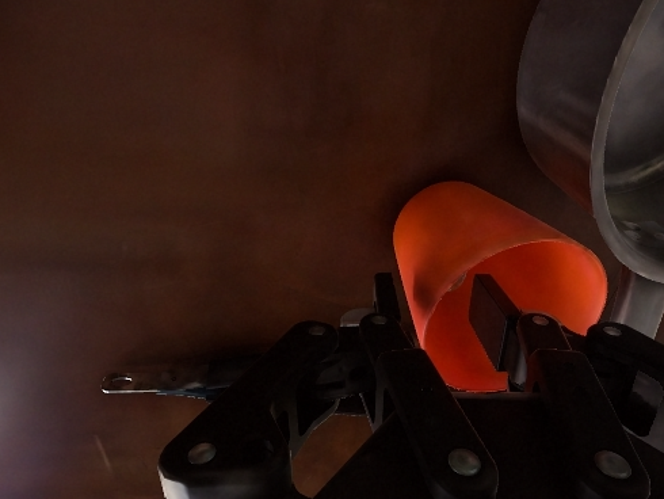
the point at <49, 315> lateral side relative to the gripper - Left
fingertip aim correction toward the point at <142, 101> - 4.7 in left, then 2.8 in up
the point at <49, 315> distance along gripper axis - 1.6 in
